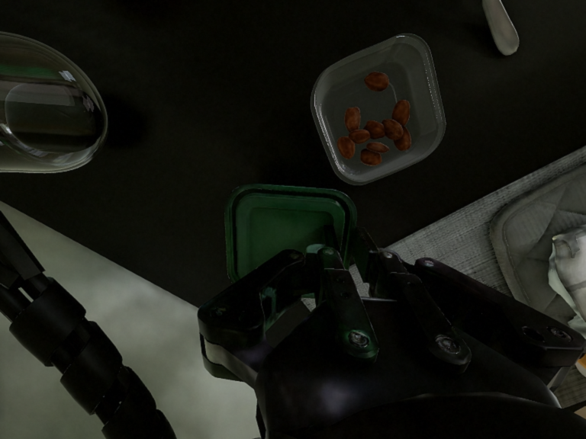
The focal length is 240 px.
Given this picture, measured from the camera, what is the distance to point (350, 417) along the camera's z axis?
39 mm

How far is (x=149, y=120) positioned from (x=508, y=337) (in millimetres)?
272

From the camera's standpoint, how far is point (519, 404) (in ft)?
0.119

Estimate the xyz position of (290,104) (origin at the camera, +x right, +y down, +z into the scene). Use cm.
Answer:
(-0.2, -9.8, 20.1)

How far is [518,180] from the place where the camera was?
212 millimetres

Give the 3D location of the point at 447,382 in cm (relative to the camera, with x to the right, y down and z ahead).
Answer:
(4.2, 4.4, 6.4)

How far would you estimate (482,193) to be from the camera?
22.0 cm

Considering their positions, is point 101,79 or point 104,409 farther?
point 101,79

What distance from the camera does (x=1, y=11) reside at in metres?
0.187

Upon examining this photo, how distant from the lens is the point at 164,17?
7.21 inches

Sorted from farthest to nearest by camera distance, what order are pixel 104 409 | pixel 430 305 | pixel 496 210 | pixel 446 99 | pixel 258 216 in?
pixel 496 210
pixel 446 99
pixel 258 216
pixel 430 305
pixel 104 409

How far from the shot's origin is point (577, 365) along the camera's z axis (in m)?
0.282

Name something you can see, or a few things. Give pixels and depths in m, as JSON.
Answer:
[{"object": "almond", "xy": [370, 159], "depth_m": 0.203}, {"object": "plastic container", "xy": [336, 97], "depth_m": 0.196}]

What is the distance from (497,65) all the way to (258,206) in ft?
0.713

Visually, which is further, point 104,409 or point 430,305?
point 430,305

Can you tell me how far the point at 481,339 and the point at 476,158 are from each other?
0.173 meters

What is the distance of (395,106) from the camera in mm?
191

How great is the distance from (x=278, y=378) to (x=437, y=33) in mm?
246
